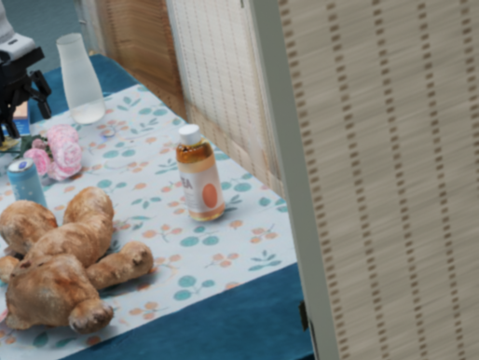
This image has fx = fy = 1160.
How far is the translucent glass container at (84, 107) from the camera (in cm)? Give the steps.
Real span: about 20.4 cm
Edges: (67, 33), (91, 122)
Span in pixels = sqrt((91 - 67)^2 + (122 - 33)^2) = 92 px
Distance = focal length * real span / span in pixels = 1160 * 20.4 / 92 = 257.2 cm
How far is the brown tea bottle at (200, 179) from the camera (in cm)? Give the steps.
Real span: about 6.8 cm
Edges: (181, 184), (218, 176)
Span in pixels = sqrt((218 - 181)^2 + (184 - 176)^2) = 38 px
Distance = focal length * real span / span in pixels = 1160 * 6.8 / 38 = 207.6 cm
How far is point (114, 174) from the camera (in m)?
2.36
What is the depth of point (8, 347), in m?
1.92
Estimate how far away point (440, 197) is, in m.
1.62
